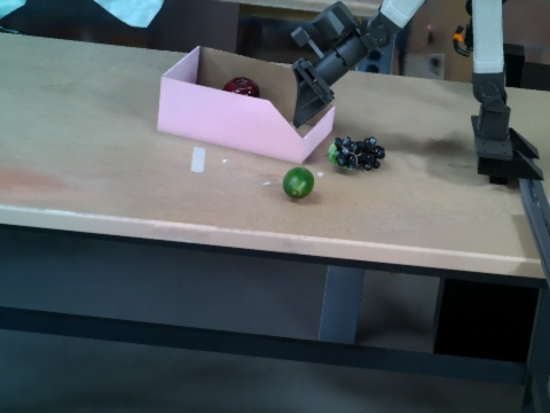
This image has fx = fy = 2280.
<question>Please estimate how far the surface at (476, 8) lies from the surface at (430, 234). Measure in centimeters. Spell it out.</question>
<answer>forty-seven centimetres</answer>
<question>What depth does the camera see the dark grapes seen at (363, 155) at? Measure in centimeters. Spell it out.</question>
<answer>four hundred forty-seven centimetres</answer>
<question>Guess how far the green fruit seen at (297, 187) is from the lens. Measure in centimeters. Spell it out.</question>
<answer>four hundred twenty-eight centimetres</answer>
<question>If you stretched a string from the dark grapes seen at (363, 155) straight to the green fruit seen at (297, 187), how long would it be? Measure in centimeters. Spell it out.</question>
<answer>twenty-four centimetres</answer>
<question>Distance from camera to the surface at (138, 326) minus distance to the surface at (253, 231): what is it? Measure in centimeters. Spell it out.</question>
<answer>one hundred centimetres</answer>
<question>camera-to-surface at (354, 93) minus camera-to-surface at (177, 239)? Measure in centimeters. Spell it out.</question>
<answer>seventy-one centimetres</answer>
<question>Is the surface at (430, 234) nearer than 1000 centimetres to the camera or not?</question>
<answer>yes</answer>
